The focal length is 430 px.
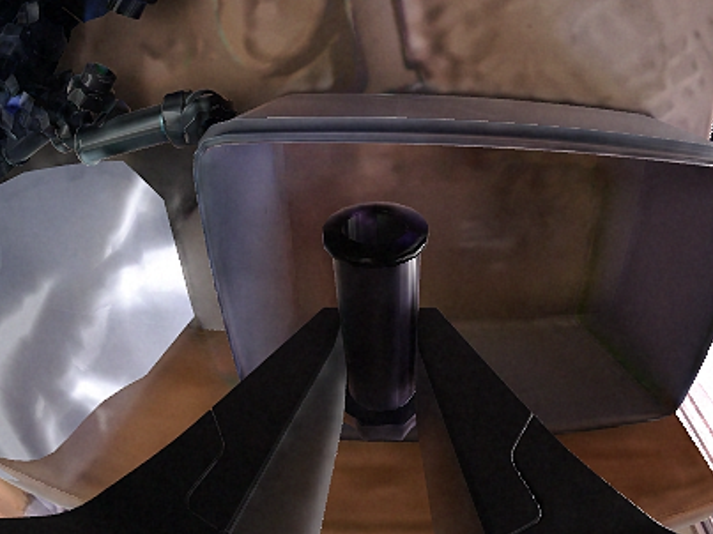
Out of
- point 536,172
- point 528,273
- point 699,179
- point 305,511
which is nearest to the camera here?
point 305,511

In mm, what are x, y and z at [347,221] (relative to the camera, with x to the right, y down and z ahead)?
(-1, -7, 65)

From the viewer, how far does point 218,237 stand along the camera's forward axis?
0.10 m

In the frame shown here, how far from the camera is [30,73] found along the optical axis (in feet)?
0.39

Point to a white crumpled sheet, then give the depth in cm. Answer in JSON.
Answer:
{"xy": [61, 276], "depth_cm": 12.7}

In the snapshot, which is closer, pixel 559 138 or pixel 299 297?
pixel 559 138

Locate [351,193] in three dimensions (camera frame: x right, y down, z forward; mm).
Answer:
(-2, -26, 148)

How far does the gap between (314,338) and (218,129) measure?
0.05 metres

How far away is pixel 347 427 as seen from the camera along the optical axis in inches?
4.97

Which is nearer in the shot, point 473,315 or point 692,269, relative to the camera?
point 692,269

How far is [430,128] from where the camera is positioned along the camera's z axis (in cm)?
8.2

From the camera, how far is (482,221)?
0.487 feet

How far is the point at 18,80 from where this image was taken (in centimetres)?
11.1

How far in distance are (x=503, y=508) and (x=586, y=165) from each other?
13.5 centimetres

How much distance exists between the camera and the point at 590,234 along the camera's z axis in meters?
0.15

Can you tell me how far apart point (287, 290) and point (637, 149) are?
0.416 ft

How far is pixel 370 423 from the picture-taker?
79mm

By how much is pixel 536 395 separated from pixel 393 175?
90 mm
